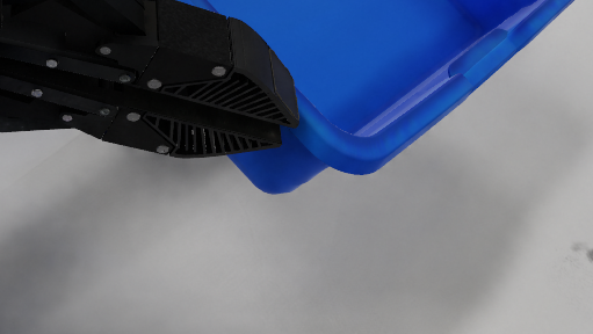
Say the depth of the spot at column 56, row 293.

approx. 47.5 cm

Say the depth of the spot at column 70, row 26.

approx. 30.9 cm

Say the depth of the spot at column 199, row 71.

approx. 33.0 cm

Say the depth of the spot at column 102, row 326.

approx. 46.7 cm

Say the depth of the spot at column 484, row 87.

approx. 70.6 cm

